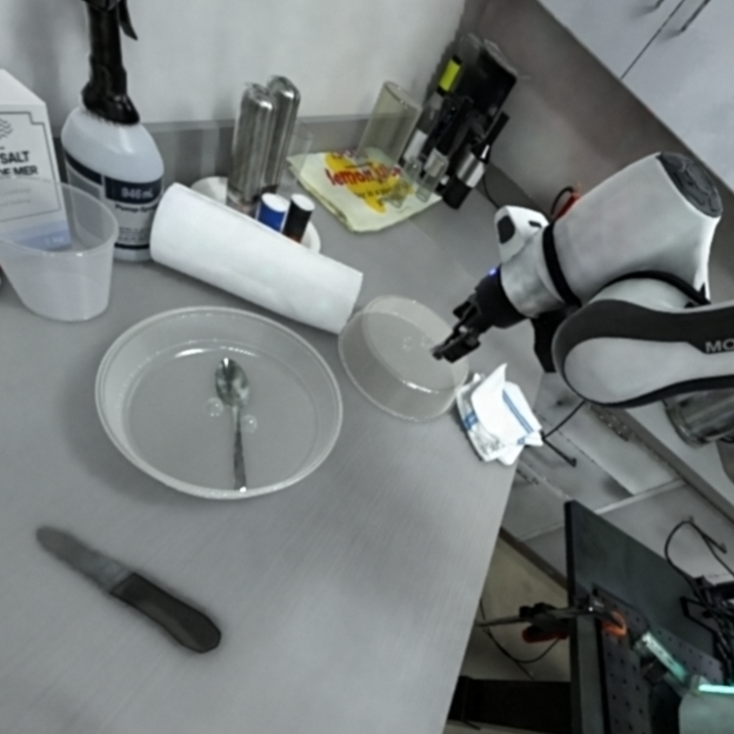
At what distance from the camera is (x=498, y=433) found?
0.64 m

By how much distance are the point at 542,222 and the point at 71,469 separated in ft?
1.88

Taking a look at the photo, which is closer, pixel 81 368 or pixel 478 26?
pixel 81 368

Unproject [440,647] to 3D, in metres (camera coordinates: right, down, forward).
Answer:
(0.096, 0.357, 0.391)

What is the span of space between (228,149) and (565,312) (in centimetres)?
65.7

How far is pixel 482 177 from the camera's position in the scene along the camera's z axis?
4.761ft

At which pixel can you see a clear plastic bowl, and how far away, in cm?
(185,426), 45.0 cm

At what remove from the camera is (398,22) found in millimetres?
977

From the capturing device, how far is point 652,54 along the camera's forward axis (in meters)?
0.95

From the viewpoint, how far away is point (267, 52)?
2.387 feet

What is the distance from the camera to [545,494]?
1.34 metres

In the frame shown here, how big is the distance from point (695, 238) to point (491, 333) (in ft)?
2.03

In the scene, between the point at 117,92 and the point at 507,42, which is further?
the point at 507,42

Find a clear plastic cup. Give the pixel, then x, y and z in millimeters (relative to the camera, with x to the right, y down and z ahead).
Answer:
(58,224), at (-339, -143, 486)

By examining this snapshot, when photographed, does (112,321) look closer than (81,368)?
No

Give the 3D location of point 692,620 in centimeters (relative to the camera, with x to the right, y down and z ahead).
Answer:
(60.2, 47.6, 53.5)

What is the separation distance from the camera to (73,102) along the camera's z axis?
1.770 feet

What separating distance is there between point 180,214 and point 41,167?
0.422ft

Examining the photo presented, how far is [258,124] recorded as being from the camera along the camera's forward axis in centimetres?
58.4
